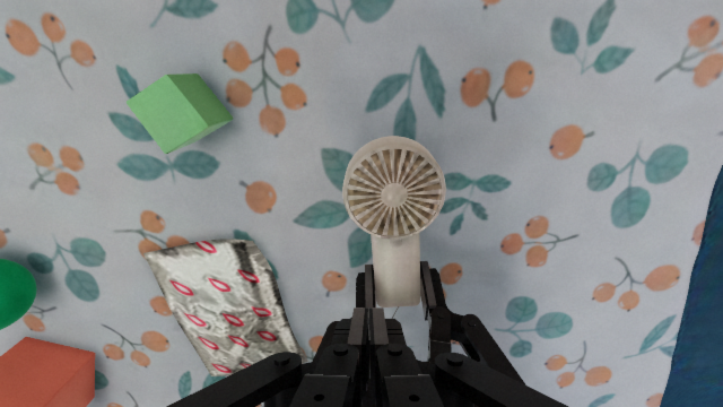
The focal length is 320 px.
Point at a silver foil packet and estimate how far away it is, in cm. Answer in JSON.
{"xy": [219, 302], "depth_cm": 29.4}
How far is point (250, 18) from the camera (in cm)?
21.4
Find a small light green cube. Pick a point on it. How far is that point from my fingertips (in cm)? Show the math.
Where the fingertips would meet: at (368, 335), depth ≈ 14.4 cm
Small light green cube: at (174, 118), depth ≈ 20.1 cm
Ahead = object depth − fingertip depth = 20.1 − 14.4 = 5.7 cm
Right of the fingertips ≈ -12.0 cm
Down from the fingertips ≈ -11.2 cm
Distance = √(ahead² + right² + down²) = √(5.7² + (-12.0)² + (-11.2)²) = 17.4 cm
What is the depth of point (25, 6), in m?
0.213
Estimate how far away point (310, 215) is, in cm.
26.8
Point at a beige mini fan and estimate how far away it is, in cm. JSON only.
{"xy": [408, 193], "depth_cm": 19.7}
